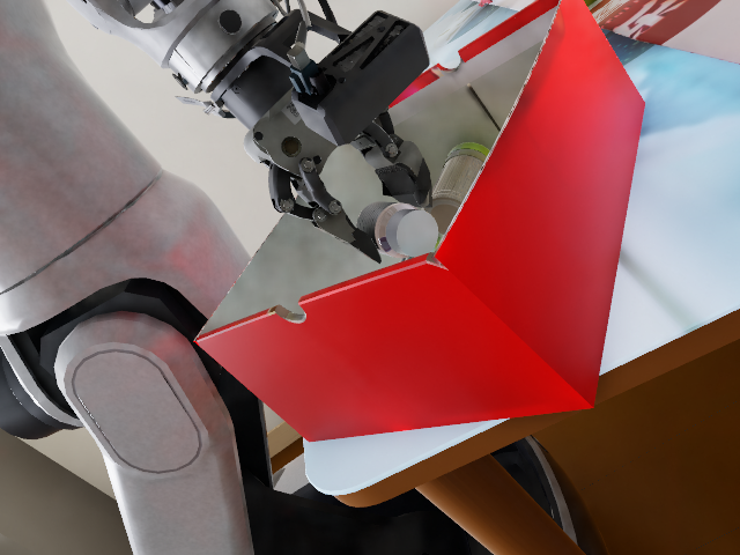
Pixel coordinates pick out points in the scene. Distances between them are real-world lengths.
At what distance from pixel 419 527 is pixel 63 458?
4.955 ft

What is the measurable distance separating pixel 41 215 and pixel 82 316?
0.107 metres

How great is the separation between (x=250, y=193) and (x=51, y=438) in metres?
1.106

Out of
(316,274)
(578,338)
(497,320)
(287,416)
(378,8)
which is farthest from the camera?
(378,8)

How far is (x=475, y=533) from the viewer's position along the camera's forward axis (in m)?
0.428

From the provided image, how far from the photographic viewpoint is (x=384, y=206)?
1.312 ft

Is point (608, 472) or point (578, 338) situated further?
point (608, 472)

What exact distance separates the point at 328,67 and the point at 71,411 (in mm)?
518

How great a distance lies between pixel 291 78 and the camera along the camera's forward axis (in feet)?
0.876

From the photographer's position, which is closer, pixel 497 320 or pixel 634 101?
pixel 497 320

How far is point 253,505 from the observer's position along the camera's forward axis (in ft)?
2.759

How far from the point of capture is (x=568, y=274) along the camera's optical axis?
0.865 feet

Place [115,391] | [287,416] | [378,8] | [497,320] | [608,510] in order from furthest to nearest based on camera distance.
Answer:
[378,8] → [608,510] → [115,391] → [287,416] → [497,320]

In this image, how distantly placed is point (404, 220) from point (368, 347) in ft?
0.396

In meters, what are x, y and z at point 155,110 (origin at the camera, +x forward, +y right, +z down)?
(1.408, -0.534, -0.416)

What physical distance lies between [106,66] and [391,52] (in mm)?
1322

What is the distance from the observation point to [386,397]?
1.004ft

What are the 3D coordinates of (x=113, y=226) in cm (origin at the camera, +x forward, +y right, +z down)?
(50.9, -23.1, -4.6)

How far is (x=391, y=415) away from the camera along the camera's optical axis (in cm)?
31.9

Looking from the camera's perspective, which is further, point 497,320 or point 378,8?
point 378,8

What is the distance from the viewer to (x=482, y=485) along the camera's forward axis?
0.407 metres

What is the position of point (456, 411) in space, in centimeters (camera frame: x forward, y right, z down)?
(29.0, 4.4, 6.9)

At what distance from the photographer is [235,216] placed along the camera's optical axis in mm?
1546
